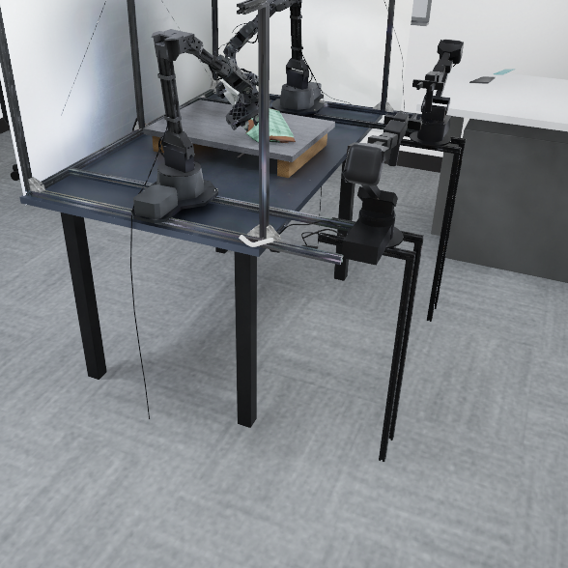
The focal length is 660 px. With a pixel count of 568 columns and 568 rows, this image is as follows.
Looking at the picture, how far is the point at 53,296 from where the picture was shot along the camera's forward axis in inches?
112.00

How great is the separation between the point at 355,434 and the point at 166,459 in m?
0.61

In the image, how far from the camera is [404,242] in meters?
3.32

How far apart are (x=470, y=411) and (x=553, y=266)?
1.05 meters

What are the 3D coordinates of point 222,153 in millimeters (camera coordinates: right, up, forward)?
(-212, 453, 2290)

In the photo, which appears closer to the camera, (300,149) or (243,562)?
(243,562)

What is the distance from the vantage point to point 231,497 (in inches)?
77.25

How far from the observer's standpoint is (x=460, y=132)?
10.242 ft

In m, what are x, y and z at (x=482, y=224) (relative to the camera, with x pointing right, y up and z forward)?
(0.907, 0.272, 3.045)

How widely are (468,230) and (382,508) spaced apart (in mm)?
1561

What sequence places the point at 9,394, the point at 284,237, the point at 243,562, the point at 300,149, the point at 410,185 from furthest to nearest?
the point at 410,185 → the point at 284,237 → the point at 9,394 → the point at 300,149 → the point at 243,562

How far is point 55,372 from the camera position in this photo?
2.42 metres

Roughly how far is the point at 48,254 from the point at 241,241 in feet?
5.66

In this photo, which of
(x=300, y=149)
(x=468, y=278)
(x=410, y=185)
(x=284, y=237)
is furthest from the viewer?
(x=410, y=185)

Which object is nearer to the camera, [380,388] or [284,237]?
[380,388]

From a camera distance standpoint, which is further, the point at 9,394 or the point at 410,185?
the point at 410,185

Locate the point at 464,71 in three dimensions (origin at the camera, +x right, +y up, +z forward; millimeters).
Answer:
(892, 1055, 3288)

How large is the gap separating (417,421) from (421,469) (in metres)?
0.21

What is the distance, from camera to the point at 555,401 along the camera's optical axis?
2355mm

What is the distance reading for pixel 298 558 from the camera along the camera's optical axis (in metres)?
1.80

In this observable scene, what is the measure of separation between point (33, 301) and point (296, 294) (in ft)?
3.67

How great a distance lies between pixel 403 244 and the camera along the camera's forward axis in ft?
10.84

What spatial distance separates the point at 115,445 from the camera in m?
2.12
